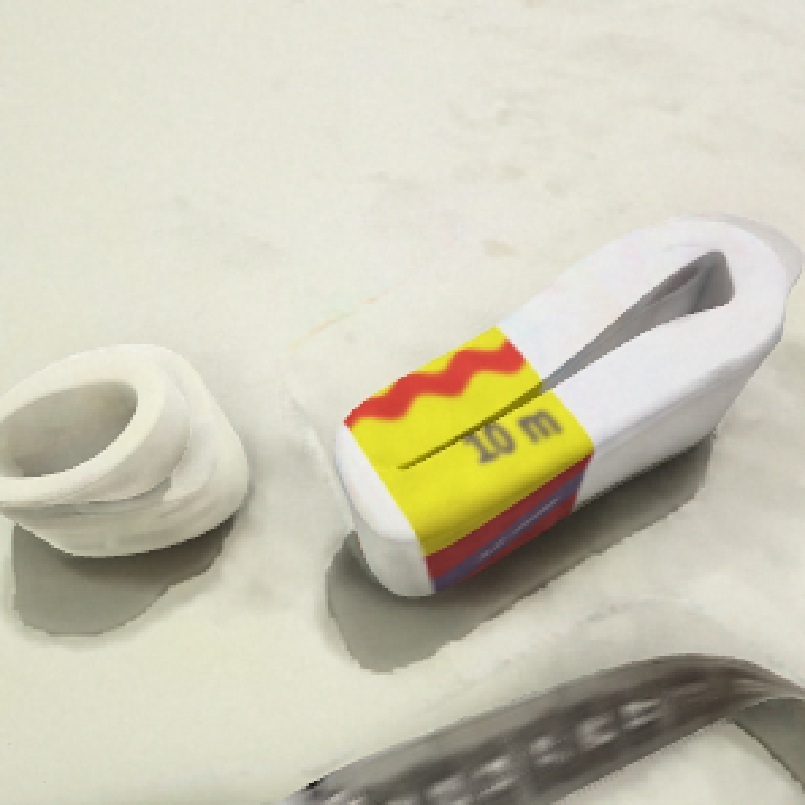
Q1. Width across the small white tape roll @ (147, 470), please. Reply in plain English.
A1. roughly 1.9 inches

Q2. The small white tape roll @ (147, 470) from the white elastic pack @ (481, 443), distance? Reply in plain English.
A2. About 2.5 inches, straight-line.

